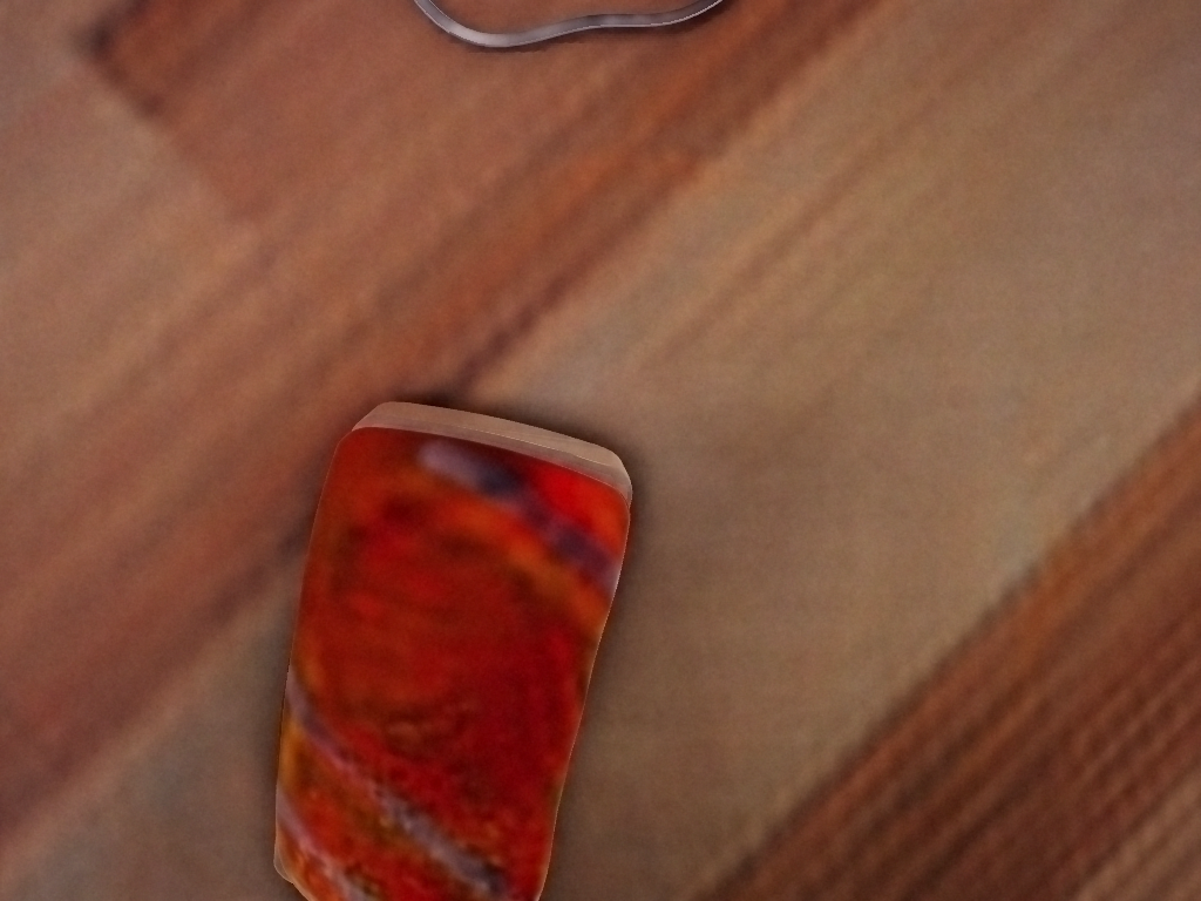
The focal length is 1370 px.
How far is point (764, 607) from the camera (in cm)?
15.9
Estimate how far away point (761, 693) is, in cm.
15.8
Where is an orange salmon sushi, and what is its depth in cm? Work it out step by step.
Location: (483, 650)
Edge pixels: (293, 637), (586, 695)
Apparent size = √((586 - 293)² + (695 - 637)²) = 299 px
Real size ≈ 2.8 cm
Depth = focal length · real size / apparent size = 1370 · 2.8 / 299 = 12.8 cm
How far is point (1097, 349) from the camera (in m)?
0.16
